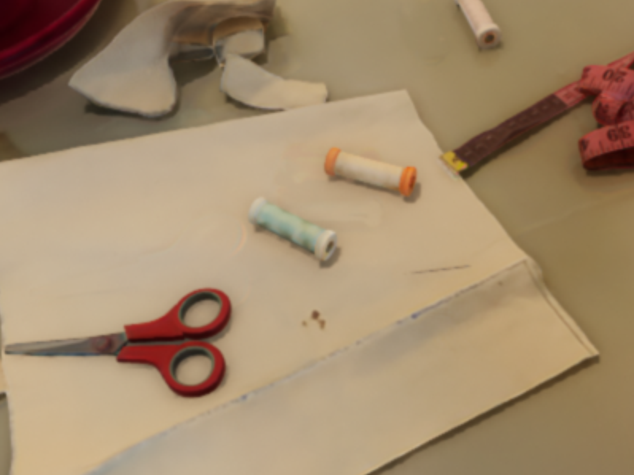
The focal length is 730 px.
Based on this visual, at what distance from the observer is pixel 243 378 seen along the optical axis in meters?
0.40

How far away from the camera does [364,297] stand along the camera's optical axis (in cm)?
42.4

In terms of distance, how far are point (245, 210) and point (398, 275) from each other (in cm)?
11.1

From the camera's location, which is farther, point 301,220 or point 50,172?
point 50,172

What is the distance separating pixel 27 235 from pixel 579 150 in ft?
1.19

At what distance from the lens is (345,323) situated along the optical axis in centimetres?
41.5

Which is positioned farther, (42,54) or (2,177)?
(42,54)

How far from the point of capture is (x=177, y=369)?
16.19 inches

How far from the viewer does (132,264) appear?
0.46 metres

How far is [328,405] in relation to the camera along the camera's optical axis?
390 millimetres

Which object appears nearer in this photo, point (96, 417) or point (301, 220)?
point (96, 417)

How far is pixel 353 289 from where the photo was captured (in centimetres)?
42.9

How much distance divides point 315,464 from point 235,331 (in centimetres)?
9.1

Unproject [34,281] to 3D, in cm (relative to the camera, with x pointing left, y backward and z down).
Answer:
(17.6, -46.0, 2.7)

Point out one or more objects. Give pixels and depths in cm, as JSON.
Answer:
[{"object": "red scissors", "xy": [132, 332], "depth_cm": 42.0}, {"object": "mint green thread spool", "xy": [301, 232], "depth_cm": 43.7}, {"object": "crumpled cream fabric offcut", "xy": [115, 75], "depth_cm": 54.2}, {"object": "cream thread spool", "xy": [359, 170], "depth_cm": 46.3}]

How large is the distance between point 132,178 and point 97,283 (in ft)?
0.28

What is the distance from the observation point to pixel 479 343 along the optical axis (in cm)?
39.9

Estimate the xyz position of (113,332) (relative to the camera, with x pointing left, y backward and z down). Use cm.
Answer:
(11.8, -43.1, 5.5)
